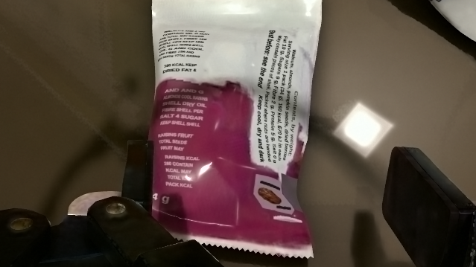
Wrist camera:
> Do you need to move left to be aligned with the spot at pixel [166, 222]? Yes or no?
Yes.
> How far does the TCP still need to travel forward to reach the level of the spot at pixel [166, 222]? I need it in m. Round it.
0.03 m.
